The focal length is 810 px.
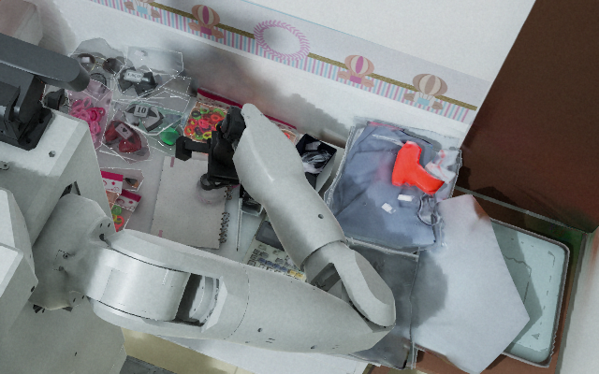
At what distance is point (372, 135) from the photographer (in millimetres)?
1684

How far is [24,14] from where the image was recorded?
5.947 feet

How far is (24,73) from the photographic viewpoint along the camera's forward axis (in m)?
0.979

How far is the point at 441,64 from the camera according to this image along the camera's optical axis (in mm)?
1533

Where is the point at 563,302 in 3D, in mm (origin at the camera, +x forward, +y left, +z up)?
(1733, -563, -246)

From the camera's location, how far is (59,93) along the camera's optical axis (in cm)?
166.3

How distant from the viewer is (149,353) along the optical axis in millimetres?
2549

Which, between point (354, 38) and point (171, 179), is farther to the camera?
point (171, 179)

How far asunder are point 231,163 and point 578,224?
2.581ft

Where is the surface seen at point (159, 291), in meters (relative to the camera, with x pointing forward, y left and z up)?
(1.034, 0.178, -0.132)

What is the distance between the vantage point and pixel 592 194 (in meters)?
1.695

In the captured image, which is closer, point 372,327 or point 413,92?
point 372,327

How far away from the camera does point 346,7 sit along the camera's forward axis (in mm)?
1490

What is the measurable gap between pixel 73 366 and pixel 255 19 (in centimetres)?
73.8

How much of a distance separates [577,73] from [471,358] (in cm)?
56.7

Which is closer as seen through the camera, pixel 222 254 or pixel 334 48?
pixel 334 48

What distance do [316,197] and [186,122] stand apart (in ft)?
1.768
